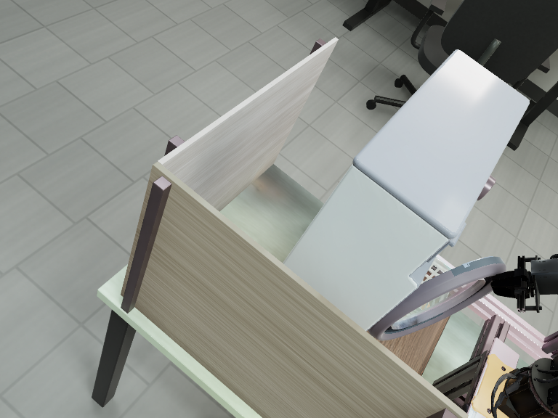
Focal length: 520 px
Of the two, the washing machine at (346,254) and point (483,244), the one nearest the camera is the washing machine at (346,254).
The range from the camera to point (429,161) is 0.627m.
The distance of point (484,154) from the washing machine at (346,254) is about 0.223m.
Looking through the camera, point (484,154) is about 0.678m away.
